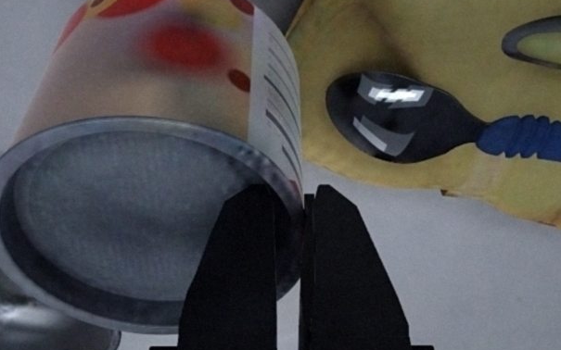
> Estimate the distance from the camera to the slender utensil at pixel (551, 36). Report lengths in cm. Roughly is fine.
about 18 centimetres
> camera to the spot at pixel (70, 292) distance pls
Report lengths in cm. Roughly is fine.
about 15 centimetres
> i need the depth for the spot at pixel (473, 24)
Report lengths in cm. Roughly is fine.
about 18 centimetres
> Camera-to-blue-handled spoon at pixel (366, 98) range? Report lengths in cm. Roughly is fine.
about 20 centimetres
> Give an estimate of the distance between the blue-handled spoon at pixel (366, 98) and the slender utensil at pixel (551, 36). Report lengths in cm. Roughly is fine.
about 5 centimetres
> Would you say the spot at pixel (83, 174) is behind the spot at pixel (508, 235), depth-wise, from the camera's view?
no
